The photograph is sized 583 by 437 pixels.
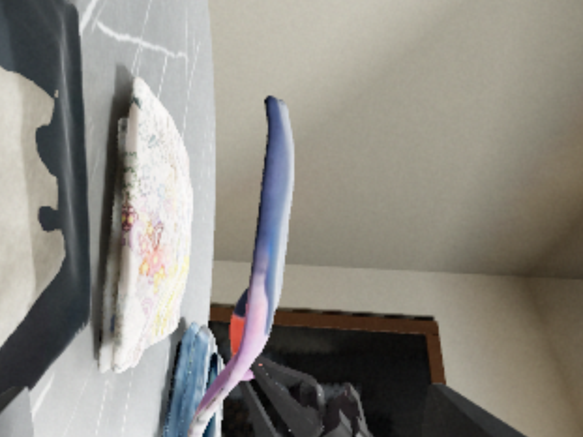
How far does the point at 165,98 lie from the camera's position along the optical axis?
66.3 centimetres

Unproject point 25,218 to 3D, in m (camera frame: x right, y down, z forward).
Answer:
(-0.127, -0.001, 0.219)

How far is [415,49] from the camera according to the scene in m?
1.845

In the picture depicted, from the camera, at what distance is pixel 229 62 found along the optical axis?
6.235ft

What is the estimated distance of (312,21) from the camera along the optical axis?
170.1 centimetres

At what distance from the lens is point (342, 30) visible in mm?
1747

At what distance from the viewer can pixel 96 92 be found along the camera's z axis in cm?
40.7

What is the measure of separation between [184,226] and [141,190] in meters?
0.147

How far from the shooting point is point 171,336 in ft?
2.627

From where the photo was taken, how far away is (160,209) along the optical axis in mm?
510

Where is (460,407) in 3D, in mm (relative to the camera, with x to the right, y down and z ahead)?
(28, 32, 97)

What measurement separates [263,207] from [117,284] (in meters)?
0.244

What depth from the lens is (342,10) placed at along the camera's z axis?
165.5 centimetres

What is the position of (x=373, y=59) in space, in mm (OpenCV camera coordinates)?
(310, -637, 1891)
